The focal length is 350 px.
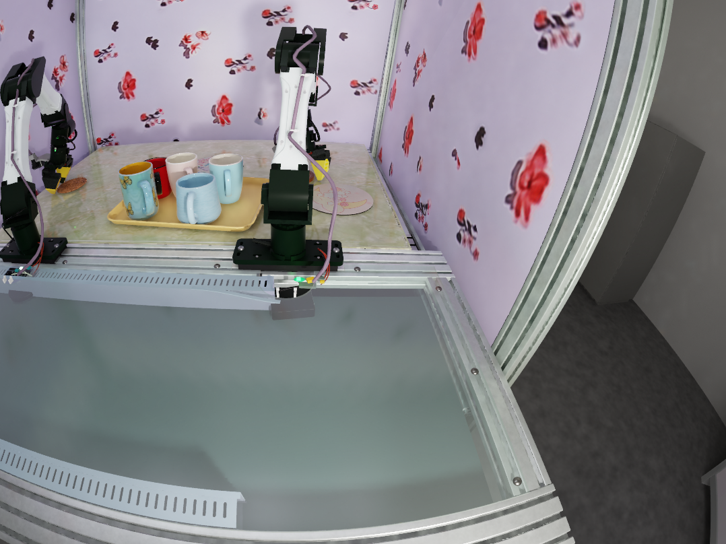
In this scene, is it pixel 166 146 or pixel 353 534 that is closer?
pixel 353 534

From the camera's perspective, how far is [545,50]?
348mm

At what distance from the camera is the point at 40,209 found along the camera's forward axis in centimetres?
46.4

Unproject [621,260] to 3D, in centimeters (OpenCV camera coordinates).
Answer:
(155.6, -5.2, 168.4)

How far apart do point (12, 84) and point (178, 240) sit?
564 millimetres

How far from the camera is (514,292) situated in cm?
46.8

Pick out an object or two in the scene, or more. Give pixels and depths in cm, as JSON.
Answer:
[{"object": "blue cup", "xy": [135, 179], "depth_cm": 60.7}]

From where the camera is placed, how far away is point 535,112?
0.39 meters

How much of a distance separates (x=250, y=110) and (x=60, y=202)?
2.435 feet

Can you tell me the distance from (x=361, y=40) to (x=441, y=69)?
1.785 feet

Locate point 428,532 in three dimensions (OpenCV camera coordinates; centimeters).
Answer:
(7.2, 28.2, 29.8)

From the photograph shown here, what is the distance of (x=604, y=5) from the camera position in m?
0.23

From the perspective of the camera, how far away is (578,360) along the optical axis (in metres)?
1.54

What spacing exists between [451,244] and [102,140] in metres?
1.40

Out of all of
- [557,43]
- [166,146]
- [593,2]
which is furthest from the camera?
[166,146]

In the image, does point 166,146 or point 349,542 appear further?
point 166,146

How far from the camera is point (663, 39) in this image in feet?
0.62

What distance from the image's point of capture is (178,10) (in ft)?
2.77
